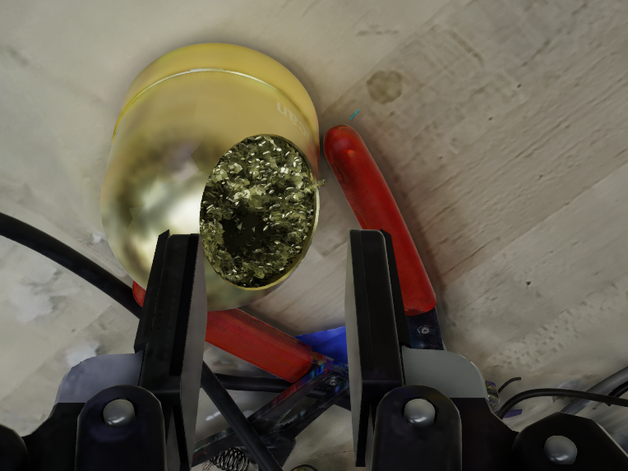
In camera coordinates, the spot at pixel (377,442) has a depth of 0.115 metres.
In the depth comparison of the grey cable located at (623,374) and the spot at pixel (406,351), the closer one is the spot at pixel (406,351).
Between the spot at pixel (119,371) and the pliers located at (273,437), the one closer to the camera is the spot at pixel (119,371).
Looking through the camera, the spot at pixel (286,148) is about 0.247 metres away.
